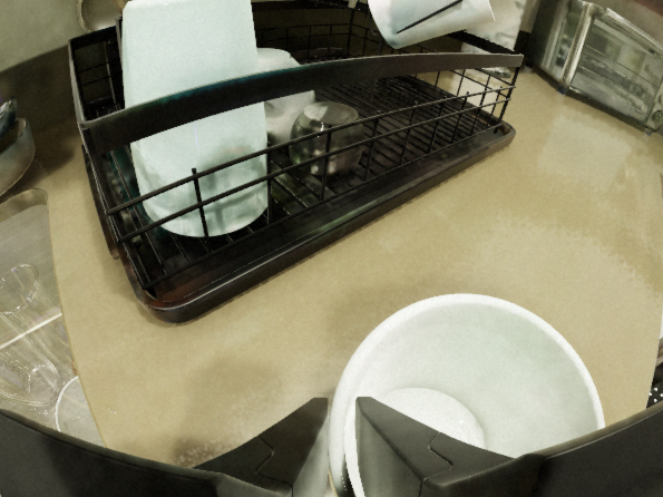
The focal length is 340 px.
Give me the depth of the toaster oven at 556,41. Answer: 66.4 centimetres
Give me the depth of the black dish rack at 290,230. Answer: 22.5 centimetres
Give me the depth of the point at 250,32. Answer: 13.9 centimetres
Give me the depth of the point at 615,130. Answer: 58.7 centimetres
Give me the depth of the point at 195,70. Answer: 12.7 centimetres
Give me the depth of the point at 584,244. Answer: 26.2 centimetres
